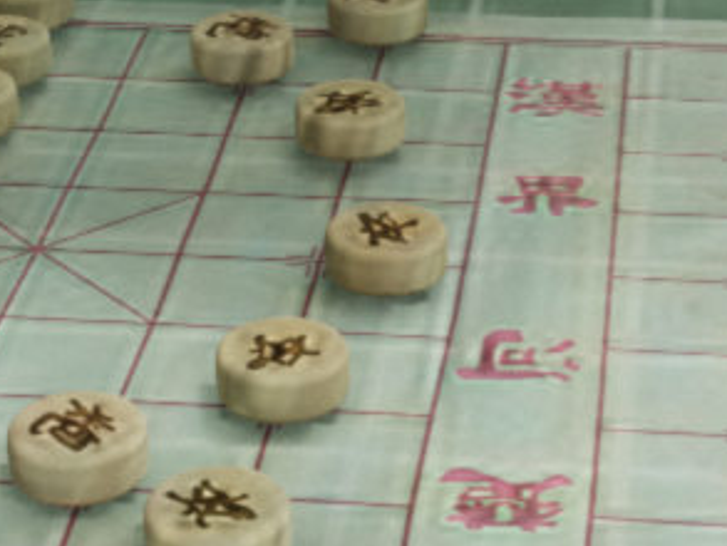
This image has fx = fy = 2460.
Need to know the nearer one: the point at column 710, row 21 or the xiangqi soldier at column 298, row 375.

The xiangqi soldier at column 298, row 375

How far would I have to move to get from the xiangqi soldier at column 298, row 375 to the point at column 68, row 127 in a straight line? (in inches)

5.7 in

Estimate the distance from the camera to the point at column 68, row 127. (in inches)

22.6 in

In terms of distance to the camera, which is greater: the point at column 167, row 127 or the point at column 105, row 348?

The point at column 167, row 127

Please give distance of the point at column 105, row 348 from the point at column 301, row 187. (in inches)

3.1 in

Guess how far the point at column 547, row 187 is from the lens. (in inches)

21.4 in

